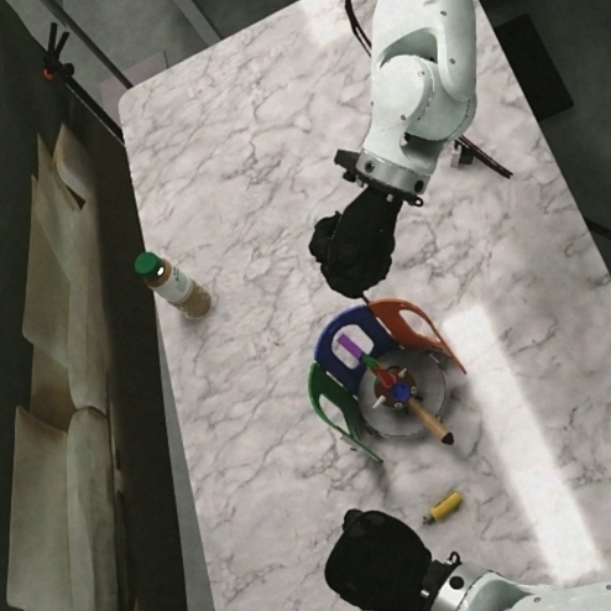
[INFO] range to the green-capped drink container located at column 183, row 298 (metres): 1.49
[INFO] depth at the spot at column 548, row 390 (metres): 1.27
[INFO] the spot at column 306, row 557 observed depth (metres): 1.32
